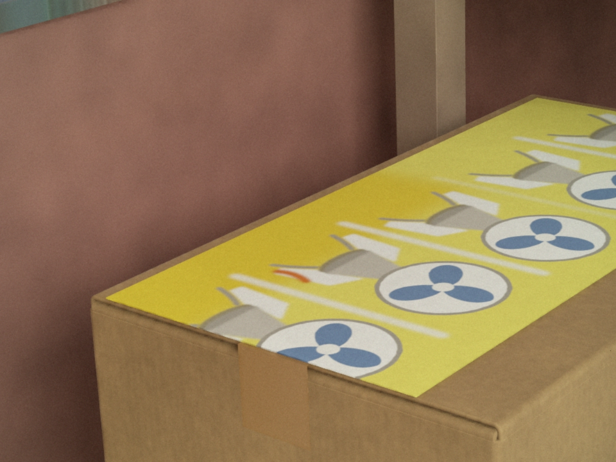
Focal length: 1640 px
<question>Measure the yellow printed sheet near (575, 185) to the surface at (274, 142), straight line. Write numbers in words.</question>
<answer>Two hundred seventy-six millimetres</answer>
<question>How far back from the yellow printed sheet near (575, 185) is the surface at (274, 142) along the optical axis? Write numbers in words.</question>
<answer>One hundred eighty-two millimetres</answer>
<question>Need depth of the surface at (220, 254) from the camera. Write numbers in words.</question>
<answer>One thousand three millimetres</answer>
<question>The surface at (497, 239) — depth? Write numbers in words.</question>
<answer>One thousand seven millimetres</answer>
